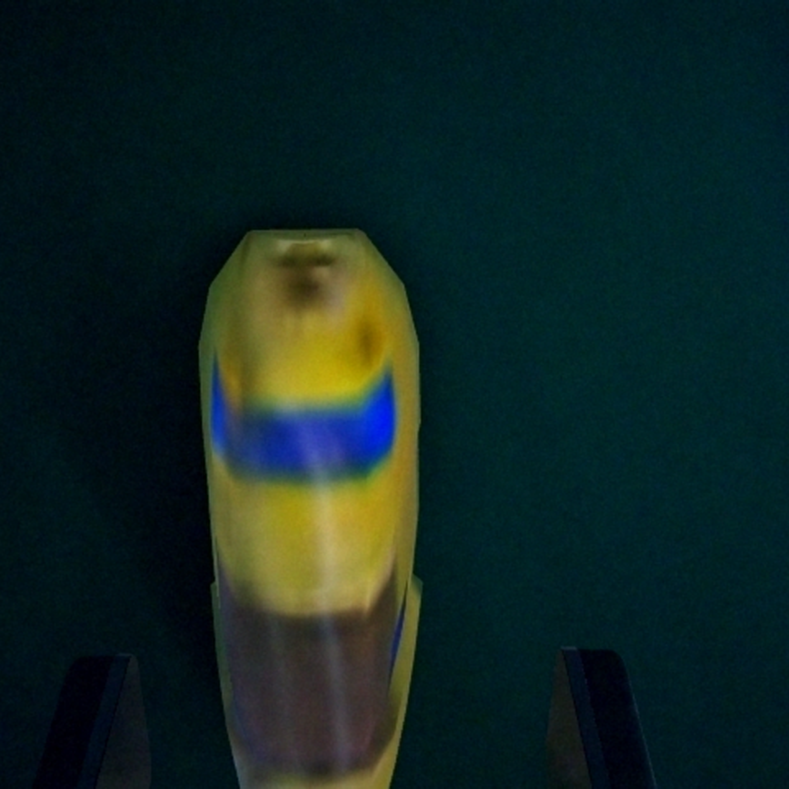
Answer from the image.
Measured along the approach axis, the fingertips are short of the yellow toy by 1 centimeter.
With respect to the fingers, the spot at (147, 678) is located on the left.
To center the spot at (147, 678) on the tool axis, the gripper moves 3 centimeters left and 4 centimeters down.
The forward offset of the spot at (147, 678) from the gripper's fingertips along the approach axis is 4 centimeters.
